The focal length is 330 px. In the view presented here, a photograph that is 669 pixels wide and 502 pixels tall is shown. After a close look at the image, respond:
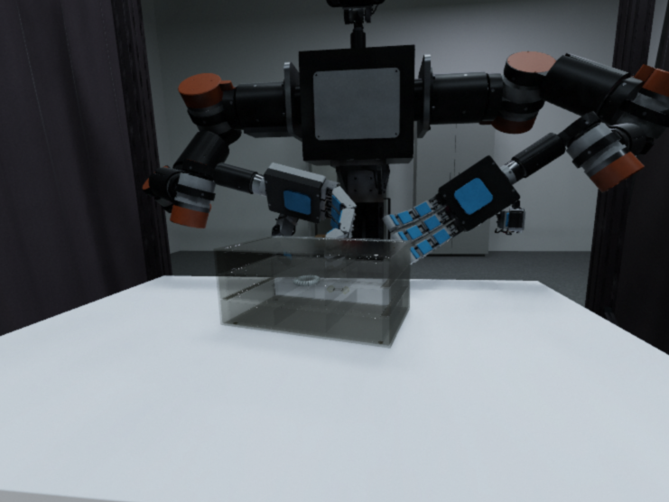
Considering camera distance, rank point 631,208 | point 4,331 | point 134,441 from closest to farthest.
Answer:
point 134,441 → point 4,331 → point 631,208

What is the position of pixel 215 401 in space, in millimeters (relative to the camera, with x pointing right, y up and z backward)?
(-100, -128, -287)

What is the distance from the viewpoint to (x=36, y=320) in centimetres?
138.2

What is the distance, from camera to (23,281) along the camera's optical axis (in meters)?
1.353

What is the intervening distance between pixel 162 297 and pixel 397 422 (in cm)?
48.7

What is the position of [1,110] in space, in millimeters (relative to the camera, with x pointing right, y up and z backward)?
(-1273, 542, -1356)

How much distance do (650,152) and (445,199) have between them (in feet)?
5.576

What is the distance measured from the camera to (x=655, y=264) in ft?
4.884

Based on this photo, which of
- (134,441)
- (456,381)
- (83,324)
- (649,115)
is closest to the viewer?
(134,441)

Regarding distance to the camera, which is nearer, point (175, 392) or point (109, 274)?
point (175, 392)

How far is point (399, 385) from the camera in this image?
0.296 m

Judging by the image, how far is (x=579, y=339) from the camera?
1.199 feet

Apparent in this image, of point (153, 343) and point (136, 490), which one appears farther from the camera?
point (153, 343)

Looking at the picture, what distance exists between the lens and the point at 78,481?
8.42 inches

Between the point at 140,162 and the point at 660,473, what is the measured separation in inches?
72.32

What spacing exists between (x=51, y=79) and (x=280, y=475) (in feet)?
6.708

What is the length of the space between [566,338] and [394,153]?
2.092 feet

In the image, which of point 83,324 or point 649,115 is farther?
point 649,115

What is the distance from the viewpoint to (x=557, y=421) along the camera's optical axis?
23.9 cm

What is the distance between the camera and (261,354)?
367 mm

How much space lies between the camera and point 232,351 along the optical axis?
377 millimetres

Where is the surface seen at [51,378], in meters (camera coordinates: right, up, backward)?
(-0.273, -0.124, -0.338)

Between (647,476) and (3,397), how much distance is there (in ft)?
1.632
